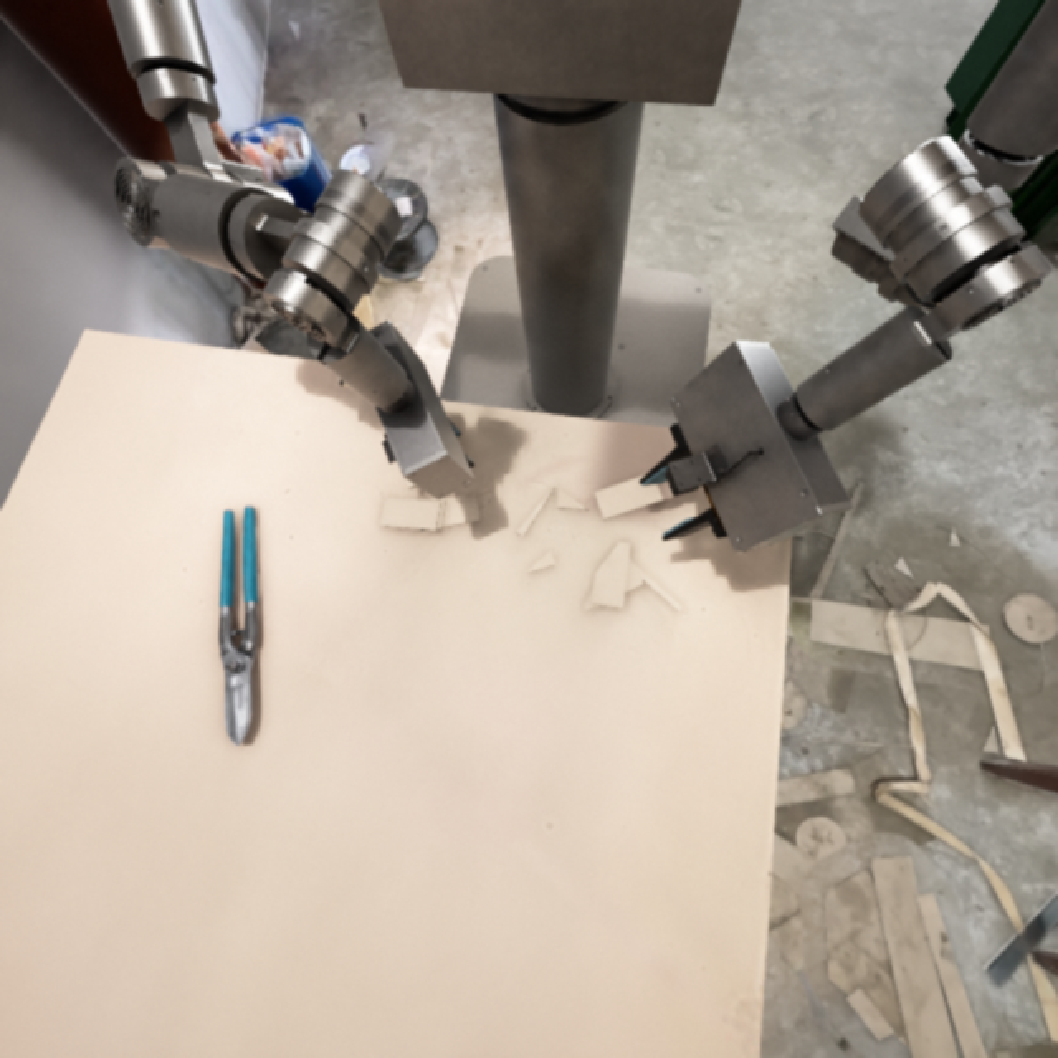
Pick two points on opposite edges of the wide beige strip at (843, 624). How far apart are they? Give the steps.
Actual size ≈ 18.5 cm
Endpoints: (810, 619), (887, 632)
Size in the image = √((887 - 810)² + (632 - 619)²) = 78 px
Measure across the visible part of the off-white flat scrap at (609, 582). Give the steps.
Actual size ≈ 6.9 cm
Endpoints: (606, 606), (615, 545)
Size in the image = √((615 - 606)² + (606 - 545)²) = 62 px
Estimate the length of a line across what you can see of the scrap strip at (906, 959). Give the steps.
Actual size ≈ 9.1 cm
Endpoints: (891, 963), (932, 953)
Size in the image = √((932 - 891)² + (963 - 953)²) = 42 px
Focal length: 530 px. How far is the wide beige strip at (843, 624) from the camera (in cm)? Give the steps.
Depth = focal length · actual size / size in the image = 530 · 18.5 / 78 = 125.7 cm
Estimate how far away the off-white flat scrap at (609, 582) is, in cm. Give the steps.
Depth = focal length · actual size / size in the image = 530 · 6.9 / 62 = 59.0 cm
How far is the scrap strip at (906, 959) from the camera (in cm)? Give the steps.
Depth = focal length · actual size / size in the image = 530 · 9.1 / 42 = 114.8 cm
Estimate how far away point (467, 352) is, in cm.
114.1
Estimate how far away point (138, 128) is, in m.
1.12
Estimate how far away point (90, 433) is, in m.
0.72
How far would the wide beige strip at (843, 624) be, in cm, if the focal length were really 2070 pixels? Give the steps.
Depth = focal length · actual size / size in the image = 2070 · 18.5 / 78 = 491.0 cm
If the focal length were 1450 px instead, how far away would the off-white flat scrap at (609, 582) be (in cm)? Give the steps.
Depth = focal length · actual size / size in the image = 1450 · 6.9 / 62 = 161.4 cm
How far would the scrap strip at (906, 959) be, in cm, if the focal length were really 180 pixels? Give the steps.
Depth = focal length · actual size / size in the image = 180 · 9.1 / 42 = 39.0 cm
